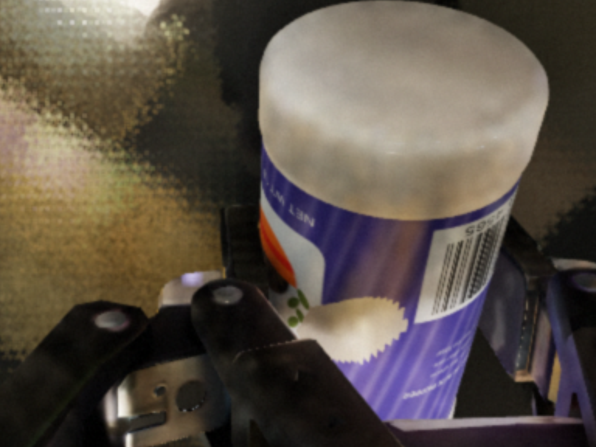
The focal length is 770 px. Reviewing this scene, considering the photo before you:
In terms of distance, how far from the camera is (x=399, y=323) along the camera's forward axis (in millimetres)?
134

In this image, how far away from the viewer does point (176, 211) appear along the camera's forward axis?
20.7 centimetres

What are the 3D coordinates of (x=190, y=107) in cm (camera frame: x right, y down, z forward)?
(-2.7, -2.9, 18.7)

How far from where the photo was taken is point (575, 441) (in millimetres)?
98

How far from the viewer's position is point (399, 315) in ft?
0.435

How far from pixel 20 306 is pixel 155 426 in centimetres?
12.2

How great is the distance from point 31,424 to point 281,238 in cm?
5.5

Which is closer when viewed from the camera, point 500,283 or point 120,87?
point 500,283

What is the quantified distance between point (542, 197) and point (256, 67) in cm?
8.8

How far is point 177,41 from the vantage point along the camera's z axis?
0.176 metres

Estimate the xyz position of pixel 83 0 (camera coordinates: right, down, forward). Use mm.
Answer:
(-48, -50, 167)

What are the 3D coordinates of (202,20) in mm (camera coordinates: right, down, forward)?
(-22, -47, 173)

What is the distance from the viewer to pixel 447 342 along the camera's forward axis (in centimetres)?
14.3

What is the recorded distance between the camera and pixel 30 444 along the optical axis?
89 millimetres

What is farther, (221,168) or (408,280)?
(221,168)

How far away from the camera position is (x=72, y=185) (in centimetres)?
19.8

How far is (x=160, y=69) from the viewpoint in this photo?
7.08 inches

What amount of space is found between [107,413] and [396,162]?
5.7 cm

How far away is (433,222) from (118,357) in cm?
5.1

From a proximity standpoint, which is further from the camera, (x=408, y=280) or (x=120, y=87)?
(x=120, y=87)

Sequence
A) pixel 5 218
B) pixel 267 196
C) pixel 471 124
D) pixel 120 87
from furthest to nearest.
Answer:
pixel 5 218, pixel 120 87, pixel 267 196, pixel 471 124

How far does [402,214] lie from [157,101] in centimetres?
8.9

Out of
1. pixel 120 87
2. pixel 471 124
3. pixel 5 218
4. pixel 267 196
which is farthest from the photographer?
pixel 5 218
